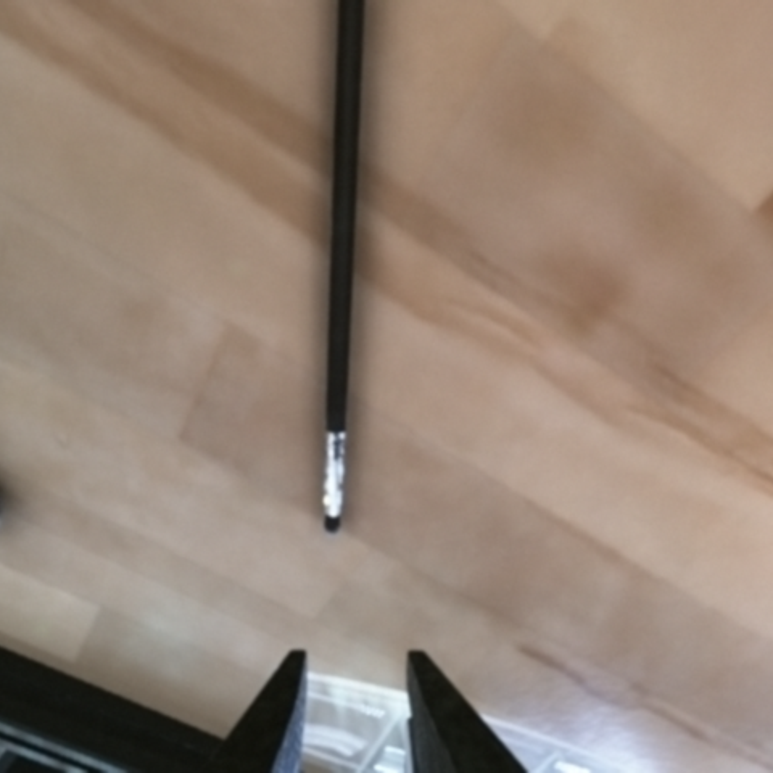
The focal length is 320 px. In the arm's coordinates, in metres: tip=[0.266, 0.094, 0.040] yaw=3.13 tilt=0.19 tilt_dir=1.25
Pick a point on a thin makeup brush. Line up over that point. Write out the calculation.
Thin makeup brush: at (345, 256)
Spot straight below the gripper: (359, 538)
Offset right in the image ≈ -0.004 m
Offset up in the image ≈ 0.091 m
Image right, in the arm's axes = (cos(yaw), sin(yaw)) = (cos(3.13), sin(3.13)) = (-1.000, 0.012)
Image up, in the arm's axes = (-sin(yaw), cos(yaw)) = (-0.012, -1.000)
Move = offset right × image right + offset up × image up = -0.004 × (-1.000, 0.012) + 0.091 × (-0.012, -1.000) = (0.003, -0.091) m
Goal = tip + move = (0.266, 0.094) + (0.003, -0.091) = (0.269, 0.003) m
Distance to move = √(0.003² + (-0.091)²) = 0.091 m
Lined up before moving (within 0.02 m)? 0.091 ≥ 0.02, so no
